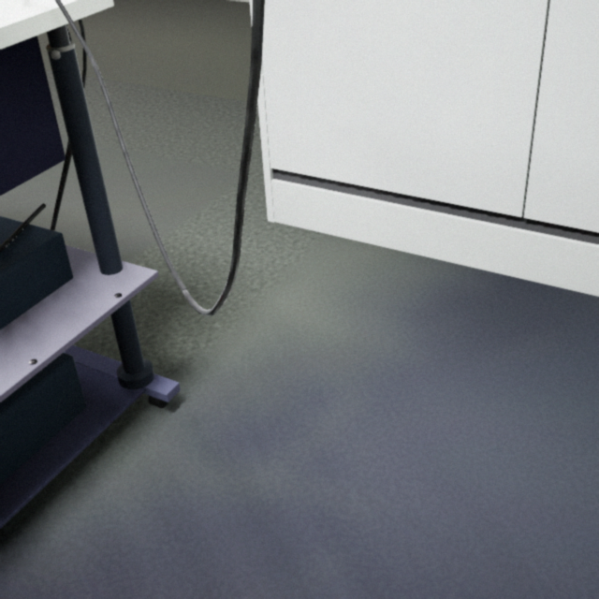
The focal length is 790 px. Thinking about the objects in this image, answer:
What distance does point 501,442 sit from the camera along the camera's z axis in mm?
1388

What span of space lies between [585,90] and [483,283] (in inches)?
18.83

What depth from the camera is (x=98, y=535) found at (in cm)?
126.3

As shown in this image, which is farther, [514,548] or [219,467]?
[219,467]

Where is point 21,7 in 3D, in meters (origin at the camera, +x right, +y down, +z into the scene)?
(-0.364, -0.383, 1.039)

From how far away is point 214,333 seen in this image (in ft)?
5.561

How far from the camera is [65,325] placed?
4.023 ft

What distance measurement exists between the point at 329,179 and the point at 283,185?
0.470 ft

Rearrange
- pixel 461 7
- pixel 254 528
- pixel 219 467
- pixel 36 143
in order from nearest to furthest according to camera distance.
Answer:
pixel 36 143 → pixel 254 528 → pixel 219 467 → pixel 461 7

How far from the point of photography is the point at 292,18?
1.750 meters

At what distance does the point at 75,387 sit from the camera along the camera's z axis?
139.3cm

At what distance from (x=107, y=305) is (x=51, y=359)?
0.138 meters

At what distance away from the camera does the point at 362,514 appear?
1.272 meters

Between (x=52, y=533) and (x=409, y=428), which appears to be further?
(x=409, y=428)

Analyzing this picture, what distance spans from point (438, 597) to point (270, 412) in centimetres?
47.8

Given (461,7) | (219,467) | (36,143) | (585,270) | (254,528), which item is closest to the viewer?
(36,143)

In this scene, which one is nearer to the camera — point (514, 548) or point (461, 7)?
point (514, 548)

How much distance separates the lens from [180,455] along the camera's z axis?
1401 mm

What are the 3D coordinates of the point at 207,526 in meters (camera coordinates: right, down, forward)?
(-0.147, 0.362, 1.267)

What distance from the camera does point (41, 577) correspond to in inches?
47.39

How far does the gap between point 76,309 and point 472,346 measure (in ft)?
2.599

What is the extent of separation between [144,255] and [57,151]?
81.5 centimetres

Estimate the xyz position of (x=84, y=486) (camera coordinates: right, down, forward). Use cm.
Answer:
(-36.6, 31.8, 135.2)
